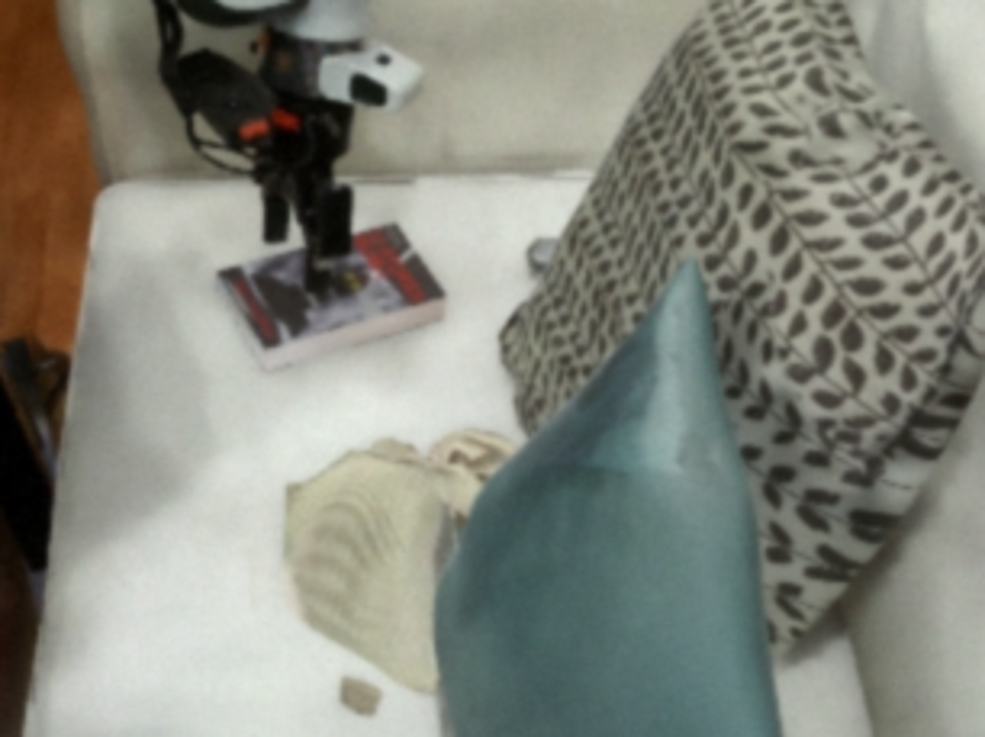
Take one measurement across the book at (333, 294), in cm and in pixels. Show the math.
Actual span: about 17.7 cm
Edges: (235, 323), (427, 268)
Span in the image = sqrt((427 - 235)^2 + (323 - 268)^2) = 200 px
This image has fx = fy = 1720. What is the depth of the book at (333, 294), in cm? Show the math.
Distance = focal length * actual span / span in the image = 1720 * 17.7 / 200 = 152.2 cm
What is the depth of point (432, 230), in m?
1.599
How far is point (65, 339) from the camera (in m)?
2.124
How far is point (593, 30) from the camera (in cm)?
158.1
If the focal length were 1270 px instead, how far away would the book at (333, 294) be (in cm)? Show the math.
Distance = focal length * actual span / span in the image = 1270 * 17.7 / 200 = 112.4 cm
